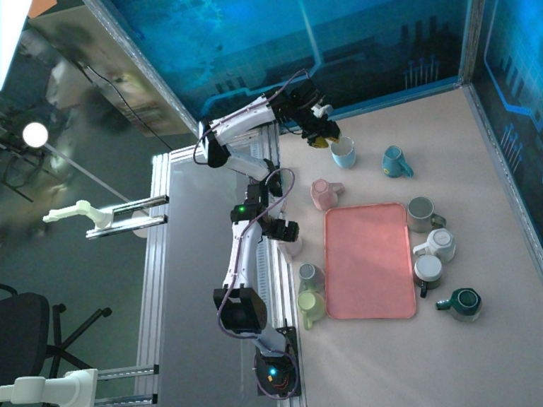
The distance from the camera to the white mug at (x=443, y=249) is 3.6 ft.
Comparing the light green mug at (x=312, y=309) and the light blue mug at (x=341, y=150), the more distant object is the light blue mug.
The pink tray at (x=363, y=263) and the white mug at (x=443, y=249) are 0.8 ft apart.
